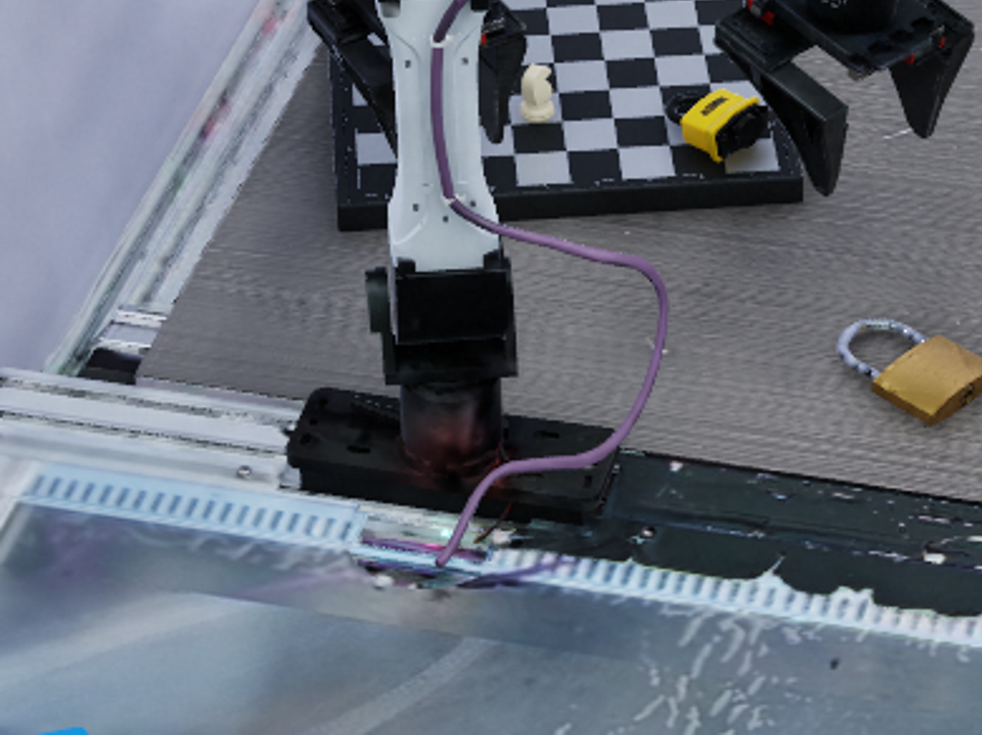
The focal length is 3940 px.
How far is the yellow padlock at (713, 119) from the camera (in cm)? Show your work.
True size ≈ 4.6 cm
Opposite edges: (695, 145), (732, 93)
Size in the image = √((732 - 695)² + (145 - 93)²) = 64 px
Depth = focal length · true size / size in the image = 3940 · 4.6 / 64 = 283.2 cm
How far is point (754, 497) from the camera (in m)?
2.440
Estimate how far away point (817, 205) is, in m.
2.689
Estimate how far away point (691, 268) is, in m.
2.629
